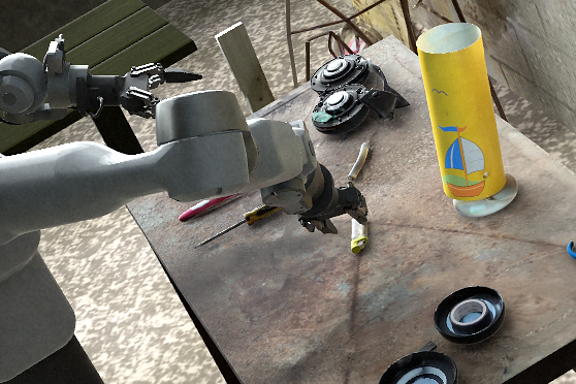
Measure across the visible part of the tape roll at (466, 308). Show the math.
Physical size ≈ 5.4 cm
Edge pixels: (451, 325), (488, 308)
Apparent size = √((488 − 451)² + (325 − 308)²) = 41 px
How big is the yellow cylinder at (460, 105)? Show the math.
Physical size ≈ 28.3 cm
Edge pixels: (441, 24), (487, 214)
Apparent size = √((487 − 441)² + (214 − 24)²) = 195 px
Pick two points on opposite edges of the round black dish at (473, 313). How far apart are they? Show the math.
Physical size ≈ 9.6 cm
Edge pixels: (436, 328), (503, 302)
Apparent size = √((503 − 436)² + (328 − 302)²) = 72 px
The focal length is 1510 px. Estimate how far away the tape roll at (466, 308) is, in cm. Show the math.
Distance from the camera = focal length × physical size ÷ apparent size = 1510 × 5.4 ÷ 41 = 198.9 cm
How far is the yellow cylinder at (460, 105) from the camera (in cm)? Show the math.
Distance from the camera = focal length × physical size ÷ apparent size = 1510 × 28.3 ÷ 195 = 219.1 cm
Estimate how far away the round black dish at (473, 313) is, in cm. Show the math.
Distance from the camera = focal length × physical size ÷ apparent size = 1510 × 9.6 ÷ 72 = 201.3 cm
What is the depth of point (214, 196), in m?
1.579
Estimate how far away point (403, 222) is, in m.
2.267
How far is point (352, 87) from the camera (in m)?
2.589
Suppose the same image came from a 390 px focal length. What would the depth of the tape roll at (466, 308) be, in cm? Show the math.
Distance from the camera = focal length × physical size ÷ apparent size = 390 × 5.4 ÷ 41 = 51.4 cm
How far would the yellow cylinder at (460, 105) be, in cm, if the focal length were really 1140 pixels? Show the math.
Distance from the camera = focal length × physical size ÷ apparent size = 1140 × 28.3 ÷ 195 = 165.4 cm
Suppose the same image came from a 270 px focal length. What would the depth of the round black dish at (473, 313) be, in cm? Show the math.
Distance from the camera = focal length × physical size ÷ apparent size = 270 × 9.6 ÷ 72 = 36.0 cm
